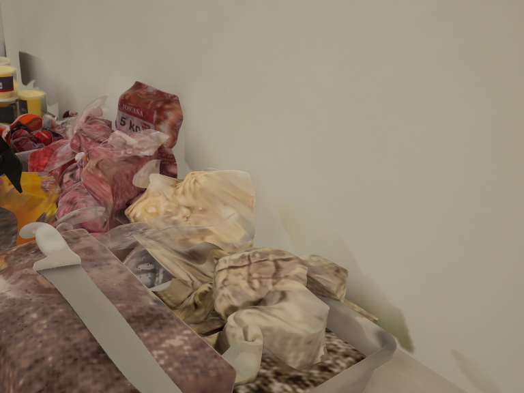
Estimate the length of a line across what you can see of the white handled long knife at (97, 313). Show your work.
Real span ~ 4.2 cm
Edges: (84, 325), (111, 302)
Span in the image = sqrt((111 - 84)**2 + (325 - 302)**2) = 35 px
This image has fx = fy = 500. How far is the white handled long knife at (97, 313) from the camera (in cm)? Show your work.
Depth = focal length * real span / span in the image = 500 * 4.2 / 35 = 60.0 cm
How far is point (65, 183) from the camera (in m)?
1.303
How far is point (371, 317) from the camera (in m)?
0.872
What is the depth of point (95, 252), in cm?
72.5
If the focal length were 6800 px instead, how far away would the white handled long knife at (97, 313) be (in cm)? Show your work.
Depth = focal length * real span / span in the image = 6800 * 4.2 / 35 = 816.0 cm
